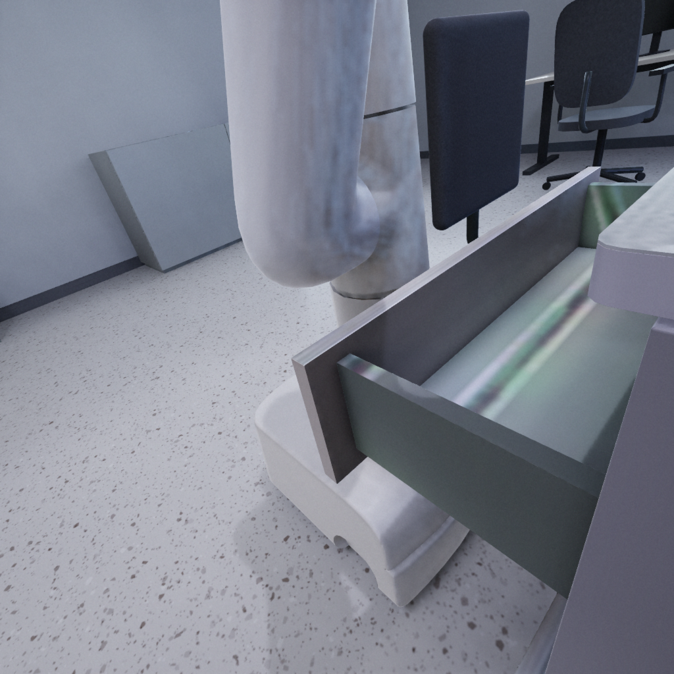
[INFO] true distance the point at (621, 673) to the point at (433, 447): 140 millimeters
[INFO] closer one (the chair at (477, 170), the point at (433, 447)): The point at (433, 447)
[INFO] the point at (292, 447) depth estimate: 822 millimeters
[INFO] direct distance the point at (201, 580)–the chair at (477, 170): 1242 millimeters
